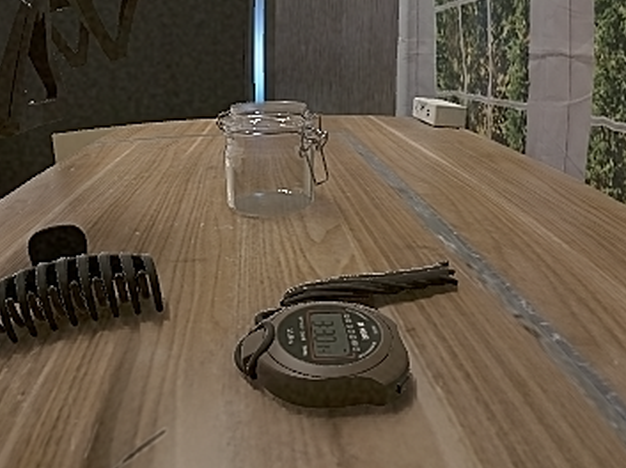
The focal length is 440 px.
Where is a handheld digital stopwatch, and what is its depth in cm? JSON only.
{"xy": [330, 346], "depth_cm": 17.8}
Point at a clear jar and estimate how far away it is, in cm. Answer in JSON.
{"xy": [273, 156], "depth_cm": 33.8}
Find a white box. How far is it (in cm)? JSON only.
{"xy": [446, 117], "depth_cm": 83.7}
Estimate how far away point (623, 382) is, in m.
0.18
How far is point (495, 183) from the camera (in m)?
0.48
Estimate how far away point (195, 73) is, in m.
1.88
